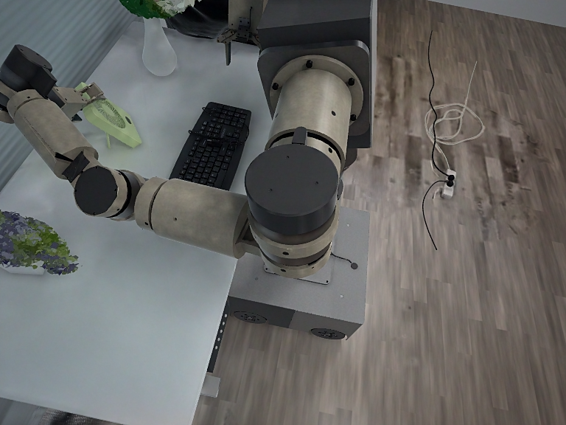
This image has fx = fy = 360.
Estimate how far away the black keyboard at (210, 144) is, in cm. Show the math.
Physical size ≈ 15.9 cm
Edge pixels: (187, 137), (241, 155)
Size in the image = sqrt((241 - 187)^2 + (155 - 137)^2) = 57 px
Depth = focal length * physical size / size in the image = 360 * 15.9 / 57 = 100.4 cm
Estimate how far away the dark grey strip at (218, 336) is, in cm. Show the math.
Physical size ≈ 14.5 cm
Edge pixels: (209, 372), (227, 304)
Size in the image = sqrt((227 - 209)^2 + (372 - 304)^2) = 70 px
Depth = focal length * physical size / size in the image = 360 * 14.5 / 70 = 74.6 cm
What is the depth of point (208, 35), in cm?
122.2
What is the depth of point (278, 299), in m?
1.32
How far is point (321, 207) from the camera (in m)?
0.39
